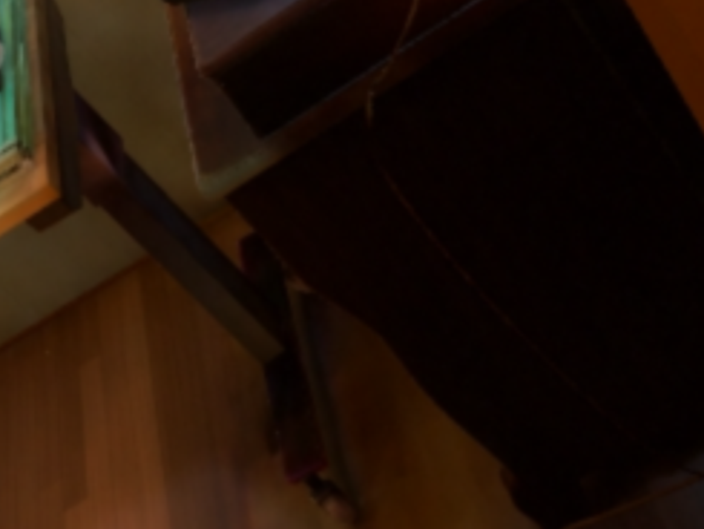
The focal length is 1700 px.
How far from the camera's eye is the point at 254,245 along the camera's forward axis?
309.7 cm

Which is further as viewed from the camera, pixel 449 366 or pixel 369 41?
pixel 449 366

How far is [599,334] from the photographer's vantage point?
7.405 feet

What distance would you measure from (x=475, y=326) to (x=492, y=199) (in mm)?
203

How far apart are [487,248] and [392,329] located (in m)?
0.164

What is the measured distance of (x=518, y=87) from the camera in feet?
6.508

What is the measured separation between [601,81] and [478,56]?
15.8 cm

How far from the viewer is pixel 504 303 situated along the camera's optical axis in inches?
86.30

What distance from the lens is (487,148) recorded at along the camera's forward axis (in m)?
2.030

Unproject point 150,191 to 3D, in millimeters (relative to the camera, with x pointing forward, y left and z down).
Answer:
(2661, 316, -115)

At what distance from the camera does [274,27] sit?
1869mm

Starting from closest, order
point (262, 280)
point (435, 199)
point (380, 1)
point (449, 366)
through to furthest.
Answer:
point (380, 1) → point (435, 199) → point (449, 366) → point (262, 280)

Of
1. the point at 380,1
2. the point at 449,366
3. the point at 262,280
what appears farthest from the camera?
the point at 262,280

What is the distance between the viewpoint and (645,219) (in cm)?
214.6

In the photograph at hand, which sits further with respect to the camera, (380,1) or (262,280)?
(262,280)

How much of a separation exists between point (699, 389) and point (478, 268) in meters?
0.409

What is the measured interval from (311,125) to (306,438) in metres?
0.893

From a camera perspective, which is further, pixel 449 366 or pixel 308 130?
pixel 449 366

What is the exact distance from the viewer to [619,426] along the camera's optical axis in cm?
231.5

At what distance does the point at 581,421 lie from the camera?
2355 millimetres

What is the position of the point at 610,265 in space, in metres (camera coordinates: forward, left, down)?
(2.184, -0.325, 0.002)

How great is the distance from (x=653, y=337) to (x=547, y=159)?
0.352 metres

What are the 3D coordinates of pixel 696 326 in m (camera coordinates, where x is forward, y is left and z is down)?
(2.279, -0.451, 0.081)
